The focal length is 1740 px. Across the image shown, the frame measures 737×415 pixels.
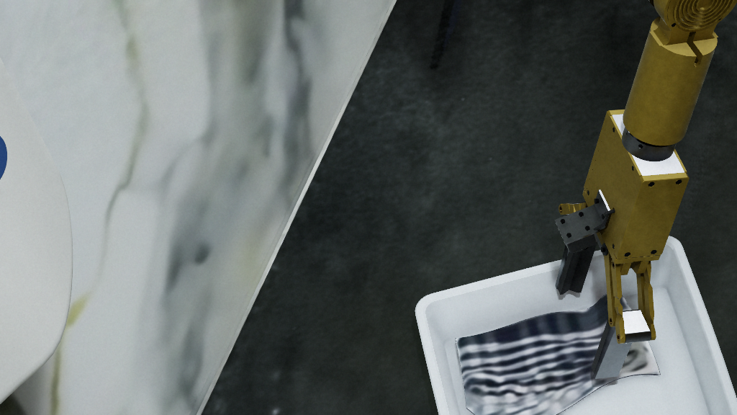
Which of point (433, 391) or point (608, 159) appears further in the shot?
point (433, 391)

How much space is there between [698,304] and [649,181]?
19.5cm

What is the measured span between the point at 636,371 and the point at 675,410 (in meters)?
0.051

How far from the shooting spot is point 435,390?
1491 millimetres

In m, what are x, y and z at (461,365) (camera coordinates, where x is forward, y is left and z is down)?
(1.548, -0.083, 0.140)

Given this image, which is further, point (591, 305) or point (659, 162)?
point (591, 305)

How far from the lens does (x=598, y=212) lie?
1.420 metres

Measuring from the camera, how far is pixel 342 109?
1.804 m

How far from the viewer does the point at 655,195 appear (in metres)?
1.353

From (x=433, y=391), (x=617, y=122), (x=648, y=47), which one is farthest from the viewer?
(x=433, y=391)

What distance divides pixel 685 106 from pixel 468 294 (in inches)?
12.68

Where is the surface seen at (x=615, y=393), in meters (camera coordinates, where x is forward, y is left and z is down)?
(1.515, -0.214, 0.161)

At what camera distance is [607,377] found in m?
1.489

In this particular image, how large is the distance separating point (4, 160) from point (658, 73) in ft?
2.074

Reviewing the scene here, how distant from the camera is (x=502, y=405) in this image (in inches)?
59.69

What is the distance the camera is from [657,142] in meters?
1.335

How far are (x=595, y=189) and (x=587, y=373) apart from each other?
184 mm

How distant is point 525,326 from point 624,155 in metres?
0.247

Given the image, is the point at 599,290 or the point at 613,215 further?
the point at 599,290

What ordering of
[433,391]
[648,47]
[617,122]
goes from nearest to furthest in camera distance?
[648,47] < [617,122] < [433,391]

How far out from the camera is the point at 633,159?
4.443 ft

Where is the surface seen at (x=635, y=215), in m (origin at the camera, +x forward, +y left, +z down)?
(1.365, -0.209, 0.006)

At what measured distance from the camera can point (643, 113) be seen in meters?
1.323
